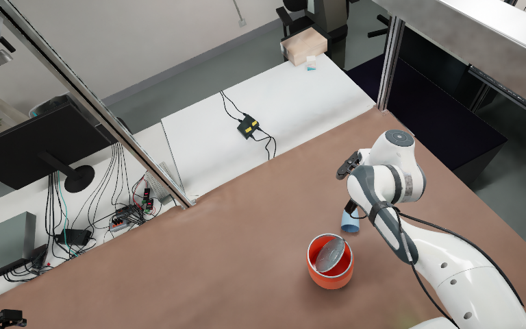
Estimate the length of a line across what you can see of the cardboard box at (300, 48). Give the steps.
True size ~ 28.7 cm
Edges: (285, 56), (323, 37)
Size in pixels = sqrt((323 - 285)**2 + (56 - 37)**2) = 42 px
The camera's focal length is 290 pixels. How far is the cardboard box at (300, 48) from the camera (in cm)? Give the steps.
Depth = focal length * true size / size in pixels = 290 * 28.7 / 42 = 198.2 cm
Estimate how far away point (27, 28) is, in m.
0.708
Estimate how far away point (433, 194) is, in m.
1.359
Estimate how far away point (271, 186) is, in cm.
154.6
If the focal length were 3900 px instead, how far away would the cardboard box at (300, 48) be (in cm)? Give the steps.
Depth = focal length * true size / size in pixels = 3900 * 28.7 / 42 = 2665.0 cm
